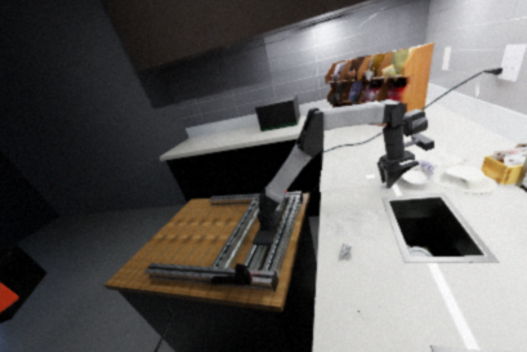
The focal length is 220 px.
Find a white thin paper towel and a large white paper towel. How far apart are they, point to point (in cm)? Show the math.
White thin paper towel: pixel (349, 219), depth ≈ 70.5 cm
Large white paper towel: pixel (338, 179), depth ≈ 93.7 cm
Gap across the image ≈ 15.3 cm
Depth gap = 93.7 − 70.5 = 23.2 cm
Total distance = √(gap across the image² + depth gap²) = √(15.3² + 23.2²) = 27.8 cm
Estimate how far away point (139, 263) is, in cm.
93.9
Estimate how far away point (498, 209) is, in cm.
61.0
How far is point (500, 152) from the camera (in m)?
0.704
